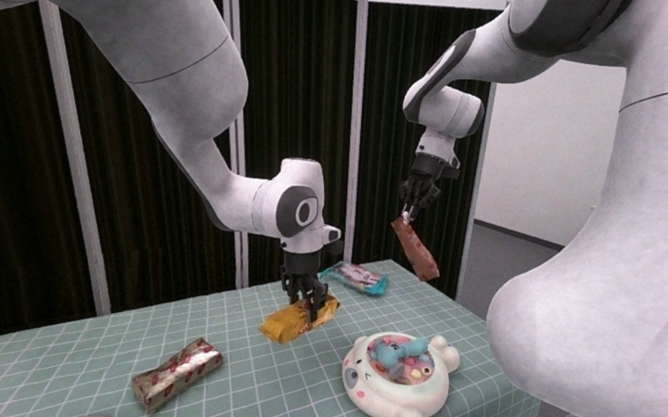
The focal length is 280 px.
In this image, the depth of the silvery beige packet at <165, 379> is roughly 531 mm.
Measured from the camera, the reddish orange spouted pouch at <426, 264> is 733 mm away.
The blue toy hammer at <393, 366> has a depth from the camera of 526 mm.
